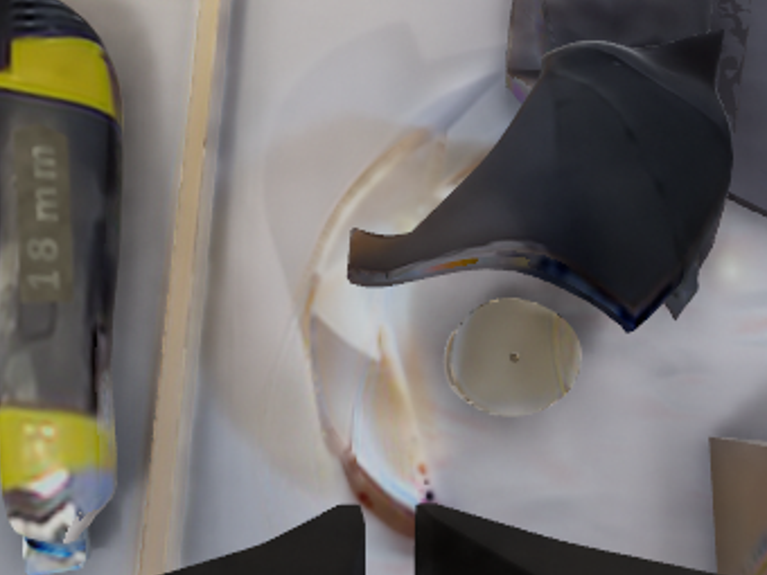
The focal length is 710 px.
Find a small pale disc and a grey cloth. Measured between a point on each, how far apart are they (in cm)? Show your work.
Small pale disc: at (490, 364), depth ~ 19.2 cm
Grey cloth: at (716, 39), depth ~ 20.0 cm
Gap in the image plane ~ 11.1 cm
Depth gap = 20.0 - 19.2 = 0.8 cm
Straight-line distance = sqrt(gap in the image plane**2 + depth gap**2) = sqrt(11.1**2 + 0.8**2) = 11.1 cm
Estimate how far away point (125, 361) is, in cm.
19.8
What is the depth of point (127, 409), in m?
0.194
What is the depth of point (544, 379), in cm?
18.9
